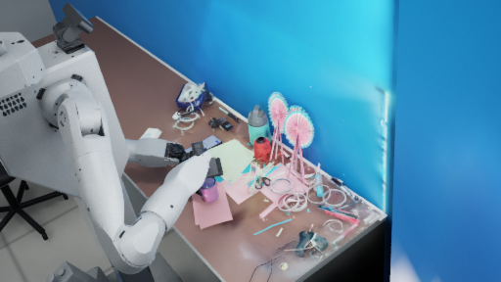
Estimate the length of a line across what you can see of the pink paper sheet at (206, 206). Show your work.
True size ≈ 12.5 cm
Edge pixels: (196, 209), (227, 201)
Apparent size = sqrt((227 - 196)^2 + (209 - 201)^2) = 32 px
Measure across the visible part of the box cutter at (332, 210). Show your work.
True size ≈ 17.0 cm
Edge pixels: (318, 205), (360, 222)
Apparent size = sqrt((360 - 318)^2 + (222 - 205)^2) = 45 px
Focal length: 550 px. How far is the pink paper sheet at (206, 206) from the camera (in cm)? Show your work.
Distance from the camera = focal length * true size / apparent size = 550 * 12.5 / 32 = 214.8 cm
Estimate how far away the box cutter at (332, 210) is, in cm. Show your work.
Distance from the camera = focal length * true size / apparent size = 550 * 17.0 / 45 = 207.8 cm
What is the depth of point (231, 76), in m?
2.498
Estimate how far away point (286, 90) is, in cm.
215.7
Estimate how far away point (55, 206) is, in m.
3.406
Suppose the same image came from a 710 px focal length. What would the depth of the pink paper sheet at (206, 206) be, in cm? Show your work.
Distance from the camera = focal length * true size / apparent size = 710 * 12.5 / 32 = 277.3 cm
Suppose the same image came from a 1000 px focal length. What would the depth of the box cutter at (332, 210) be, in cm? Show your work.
Distance from the camera = focal length * true size / apparent size = 1000 * 17.0 / 45 = 377.8 cm
